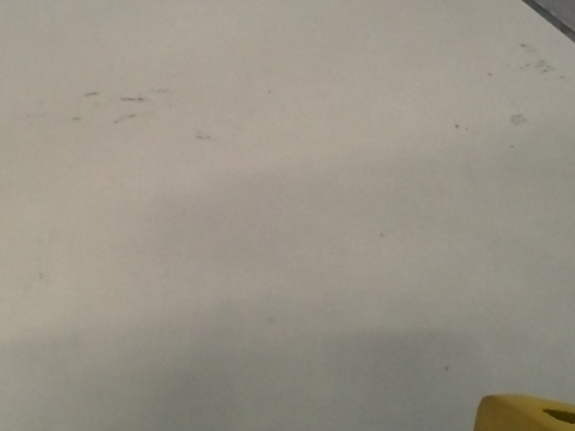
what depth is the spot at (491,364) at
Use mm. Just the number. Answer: 170
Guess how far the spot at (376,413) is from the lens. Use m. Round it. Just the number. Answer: 0.16
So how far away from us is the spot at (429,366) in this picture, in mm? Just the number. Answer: 168
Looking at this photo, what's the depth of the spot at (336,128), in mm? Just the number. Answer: 244
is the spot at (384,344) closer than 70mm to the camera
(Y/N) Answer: N
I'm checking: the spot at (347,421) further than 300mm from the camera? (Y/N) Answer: N
